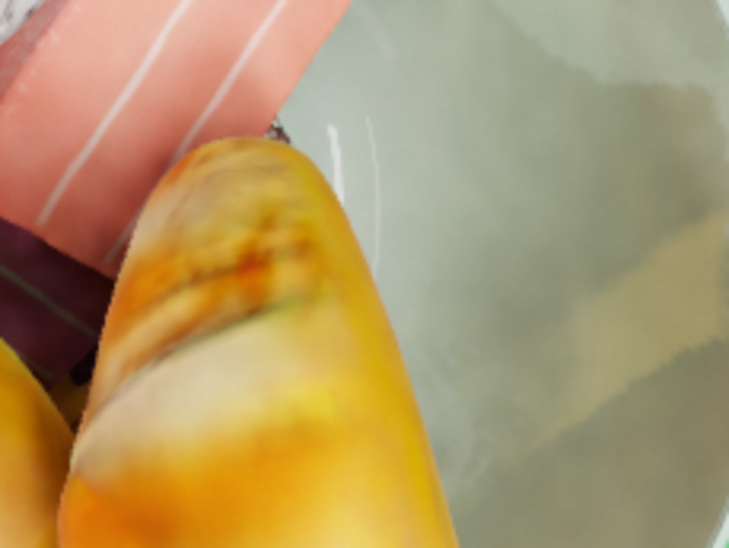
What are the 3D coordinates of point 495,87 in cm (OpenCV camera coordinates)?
(2.1, -3.0, 25.0)

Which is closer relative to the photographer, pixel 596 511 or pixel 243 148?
pixel 243 148

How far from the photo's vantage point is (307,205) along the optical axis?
18.3cm

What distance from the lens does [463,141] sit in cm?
26.1

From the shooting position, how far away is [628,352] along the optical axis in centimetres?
24.1

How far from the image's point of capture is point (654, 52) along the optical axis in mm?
209

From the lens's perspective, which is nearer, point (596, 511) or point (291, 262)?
point (291, 262)

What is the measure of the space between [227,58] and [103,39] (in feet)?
0.057

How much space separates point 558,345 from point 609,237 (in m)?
0.023

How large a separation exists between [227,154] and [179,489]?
4.6 centimetres

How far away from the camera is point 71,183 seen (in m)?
0.210

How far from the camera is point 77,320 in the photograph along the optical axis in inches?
10.05

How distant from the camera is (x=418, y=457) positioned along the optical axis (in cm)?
16.8

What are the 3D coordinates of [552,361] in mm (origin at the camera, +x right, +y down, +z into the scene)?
(31, 14, 256)

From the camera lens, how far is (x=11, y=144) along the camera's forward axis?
204 millimetres

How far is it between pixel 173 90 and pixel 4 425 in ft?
0.179
